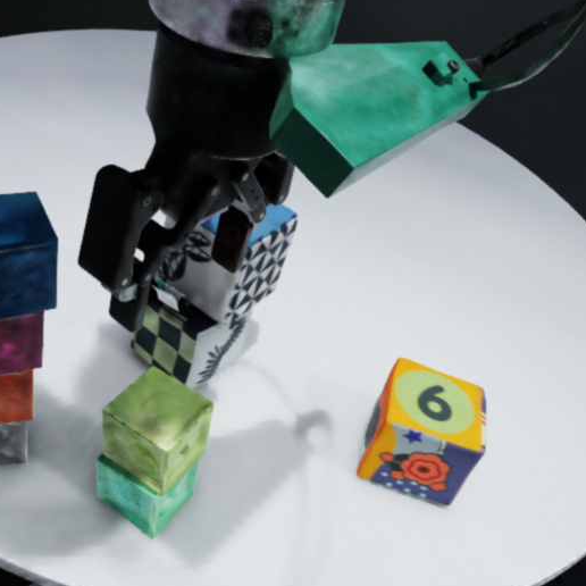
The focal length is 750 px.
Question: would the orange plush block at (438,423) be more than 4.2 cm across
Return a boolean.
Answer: True

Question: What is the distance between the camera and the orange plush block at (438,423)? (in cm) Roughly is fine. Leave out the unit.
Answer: 57

